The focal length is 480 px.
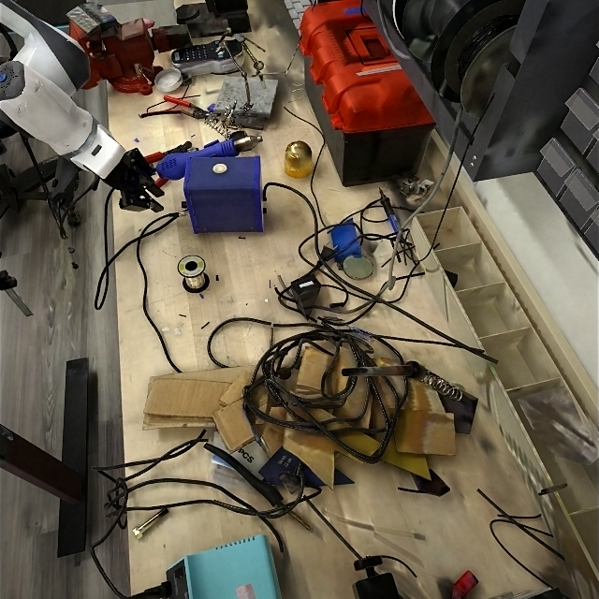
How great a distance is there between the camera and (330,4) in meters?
1.179

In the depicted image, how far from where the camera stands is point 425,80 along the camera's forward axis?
824 millimetres

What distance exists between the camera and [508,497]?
0.759 meters

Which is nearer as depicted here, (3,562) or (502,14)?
(502,14)

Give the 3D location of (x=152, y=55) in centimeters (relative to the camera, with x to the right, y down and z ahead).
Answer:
(-39.5, -65.4, 129.2)

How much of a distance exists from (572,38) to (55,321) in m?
2.001

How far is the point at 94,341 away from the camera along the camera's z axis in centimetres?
195.5

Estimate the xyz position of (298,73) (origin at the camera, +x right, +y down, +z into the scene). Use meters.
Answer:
(-0.004, -0.652, 1.389)

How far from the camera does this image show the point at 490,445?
80.4 centimetres

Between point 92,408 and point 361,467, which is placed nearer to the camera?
point 361,467

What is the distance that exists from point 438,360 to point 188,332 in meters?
0.471

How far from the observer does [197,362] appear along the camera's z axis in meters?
0.882

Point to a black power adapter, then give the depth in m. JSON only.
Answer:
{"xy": [307, 292], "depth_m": 0.916}

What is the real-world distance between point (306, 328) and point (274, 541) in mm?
372

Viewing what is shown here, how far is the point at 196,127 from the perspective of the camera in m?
1.250

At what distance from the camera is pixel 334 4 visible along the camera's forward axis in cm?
117.8

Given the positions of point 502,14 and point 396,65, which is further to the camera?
point 396,65

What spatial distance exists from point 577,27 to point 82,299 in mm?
1985

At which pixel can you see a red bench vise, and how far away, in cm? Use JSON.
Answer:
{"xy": [136, 58], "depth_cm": 128.8}
